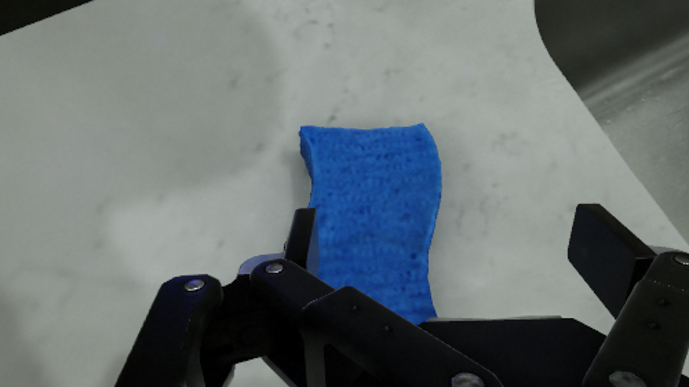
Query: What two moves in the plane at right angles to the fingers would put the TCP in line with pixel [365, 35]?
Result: Go 22 mm left and 51 mm up.
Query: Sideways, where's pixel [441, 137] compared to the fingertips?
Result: It's 21 mm right.
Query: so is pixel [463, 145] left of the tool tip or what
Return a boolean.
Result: False
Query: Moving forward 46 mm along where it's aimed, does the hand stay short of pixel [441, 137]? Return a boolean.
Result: True
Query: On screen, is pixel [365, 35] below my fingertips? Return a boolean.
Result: False.
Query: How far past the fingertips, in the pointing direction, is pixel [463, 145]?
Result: Around 106 mm forward.
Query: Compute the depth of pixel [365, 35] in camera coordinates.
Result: Maybe 291 mm.
